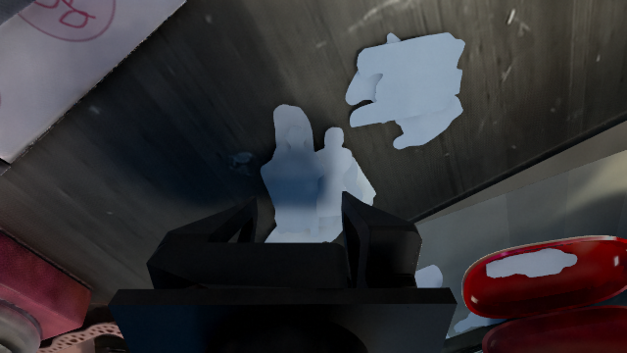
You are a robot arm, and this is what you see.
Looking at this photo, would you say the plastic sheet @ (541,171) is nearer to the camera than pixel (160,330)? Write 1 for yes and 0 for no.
0

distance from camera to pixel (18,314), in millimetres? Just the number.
217

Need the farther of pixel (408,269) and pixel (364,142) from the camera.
pixel (364,142)

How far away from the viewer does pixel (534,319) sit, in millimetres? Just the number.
280

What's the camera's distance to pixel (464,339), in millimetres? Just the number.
400

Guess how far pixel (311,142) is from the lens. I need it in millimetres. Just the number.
203

